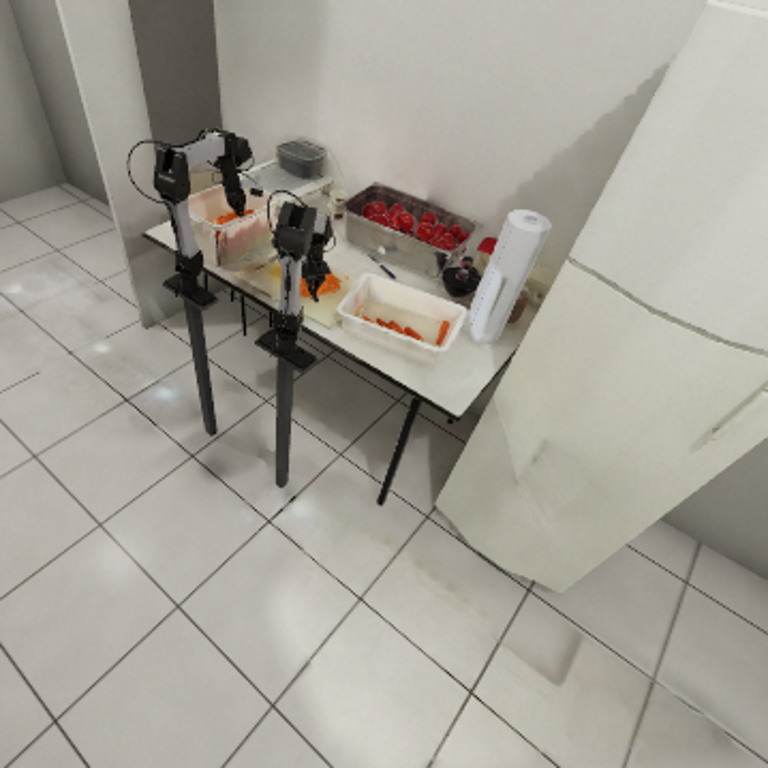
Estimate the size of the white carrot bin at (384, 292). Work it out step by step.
Physical size ≈ 40.0 cm
Edges: (344, 298), (455, 338)
Apparent size = √((455 - 344)² + (338 - 298)²) = 118 px
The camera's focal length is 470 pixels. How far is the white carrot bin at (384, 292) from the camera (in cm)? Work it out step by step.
Distance from the camera = focal length · physical size / apparent size = 470 · 40.0 / 118 = 159.3 cm
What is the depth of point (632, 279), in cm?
107.7
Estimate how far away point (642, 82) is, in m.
1.41
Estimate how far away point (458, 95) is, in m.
1.73
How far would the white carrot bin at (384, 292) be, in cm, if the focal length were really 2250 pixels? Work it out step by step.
Distance from the camera = focal length · physical size / apparent size = 2250 · 40.0 / 118 = 762.7 cm
